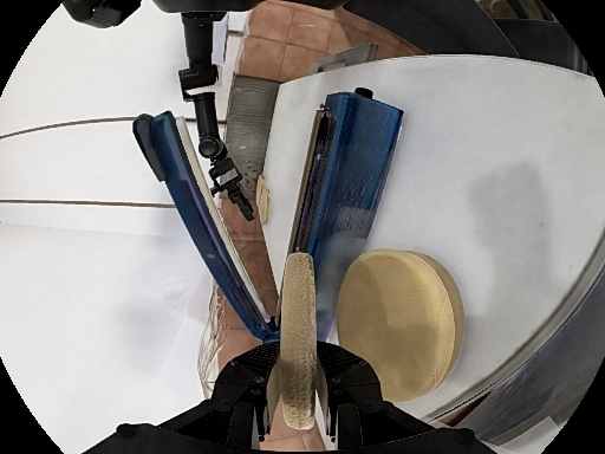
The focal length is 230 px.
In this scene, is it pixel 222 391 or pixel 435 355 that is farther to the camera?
pixel 435 355

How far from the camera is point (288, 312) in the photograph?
115mm

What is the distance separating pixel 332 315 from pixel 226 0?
56.4 cm

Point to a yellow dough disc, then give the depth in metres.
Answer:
(298, 313), 0.112 metres

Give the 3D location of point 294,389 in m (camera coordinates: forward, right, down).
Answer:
(0.096, -0.004, 0.084)

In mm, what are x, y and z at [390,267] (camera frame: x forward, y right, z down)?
(171, 71, 33)

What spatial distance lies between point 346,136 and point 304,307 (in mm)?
161

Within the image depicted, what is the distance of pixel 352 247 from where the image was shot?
0.26m

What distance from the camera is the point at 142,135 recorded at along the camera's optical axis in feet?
0.52

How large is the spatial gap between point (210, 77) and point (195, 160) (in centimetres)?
58.3

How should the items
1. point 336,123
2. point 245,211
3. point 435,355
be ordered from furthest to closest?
point 245,211 > point 336,123 > point 435,355

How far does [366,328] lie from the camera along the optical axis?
0.19 metres

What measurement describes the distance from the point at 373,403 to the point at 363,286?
0.15 m

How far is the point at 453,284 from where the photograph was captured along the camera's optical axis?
0.14 meters

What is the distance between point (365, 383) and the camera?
0.07 meters

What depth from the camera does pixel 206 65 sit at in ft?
1.77

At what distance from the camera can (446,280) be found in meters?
0.14

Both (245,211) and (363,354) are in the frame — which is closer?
(363,354)
